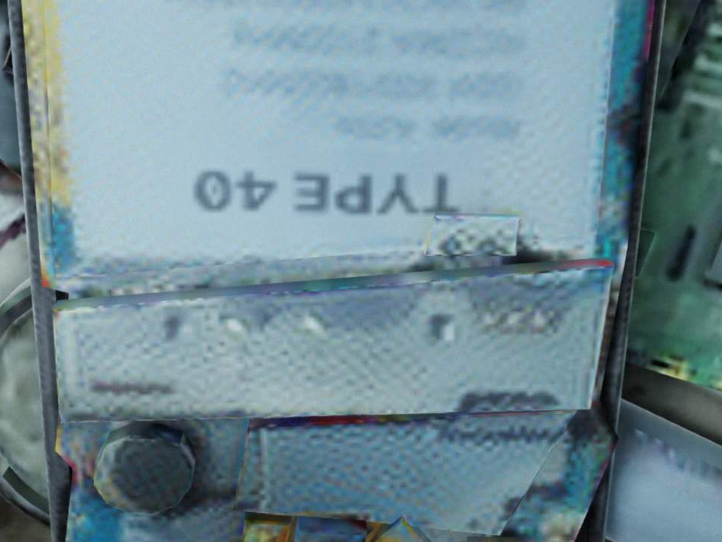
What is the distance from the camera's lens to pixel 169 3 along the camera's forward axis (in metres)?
0.107

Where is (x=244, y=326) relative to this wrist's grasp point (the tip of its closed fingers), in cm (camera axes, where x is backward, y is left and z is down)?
(-2.5, 0.7, -0.7)

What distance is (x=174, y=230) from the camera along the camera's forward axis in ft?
0.376

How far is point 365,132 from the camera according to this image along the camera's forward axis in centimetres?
11.2

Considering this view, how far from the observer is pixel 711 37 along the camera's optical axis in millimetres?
131

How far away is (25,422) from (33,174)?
0.038 meters

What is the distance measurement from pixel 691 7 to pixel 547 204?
1.22 inches

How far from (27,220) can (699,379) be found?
0.082m

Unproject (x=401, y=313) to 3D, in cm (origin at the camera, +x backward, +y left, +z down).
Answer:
(-11.6, -0.4, 0.4)

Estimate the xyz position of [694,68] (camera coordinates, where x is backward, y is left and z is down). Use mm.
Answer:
(-132, -38, -23)

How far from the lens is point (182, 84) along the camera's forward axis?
110 mm

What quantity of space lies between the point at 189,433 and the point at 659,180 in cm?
6.2

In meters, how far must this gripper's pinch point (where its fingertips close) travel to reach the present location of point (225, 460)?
0.036

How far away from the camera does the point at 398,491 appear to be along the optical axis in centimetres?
12.5

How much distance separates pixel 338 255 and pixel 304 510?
0.029 m

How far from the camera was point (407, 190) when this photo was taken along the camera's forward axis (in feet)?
0.375

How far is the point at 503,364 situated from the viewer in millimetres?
118

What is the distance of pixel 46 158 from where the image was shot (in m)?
0.112

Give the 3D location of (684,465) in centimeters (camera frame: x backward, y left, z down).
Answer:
(-13.6, -3.8, 2.3)

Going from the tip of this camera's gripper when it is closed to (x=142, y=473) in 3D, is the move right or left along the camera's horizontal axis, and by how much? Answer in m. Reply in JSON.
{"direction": "left", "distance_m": 0.018}

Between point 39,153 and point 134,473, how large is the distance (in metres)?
0.035
